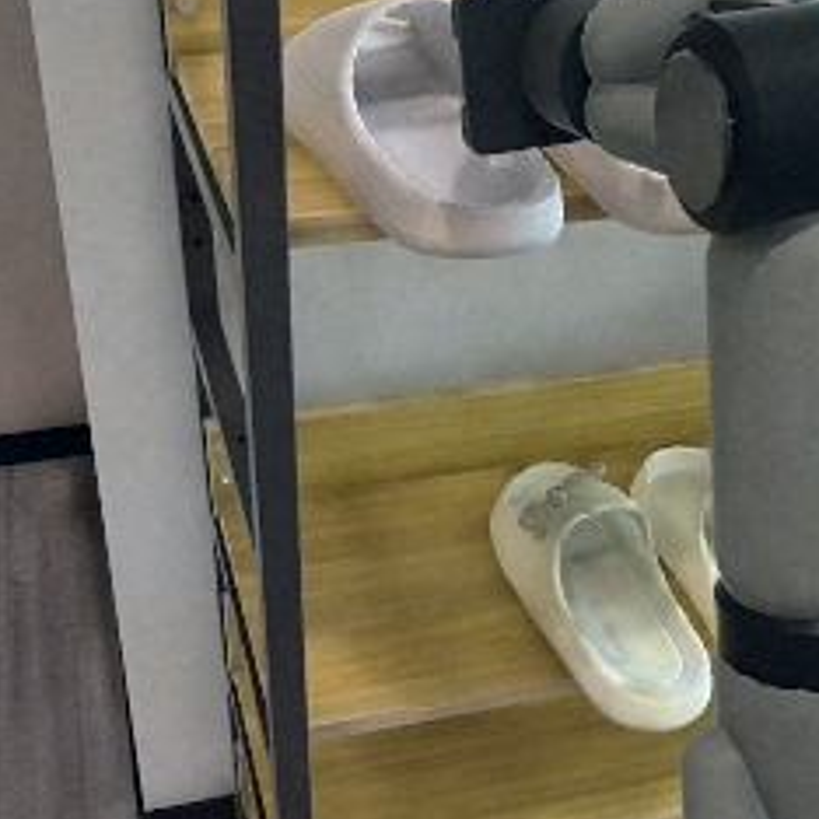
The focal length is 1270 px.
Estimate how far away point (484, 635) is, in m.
0.899
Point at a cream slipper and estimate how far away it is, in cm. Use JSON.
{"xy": [624, 607], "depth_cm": 89.0}
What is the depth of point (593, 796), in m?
1.011
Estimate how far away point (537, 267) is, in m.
1.021
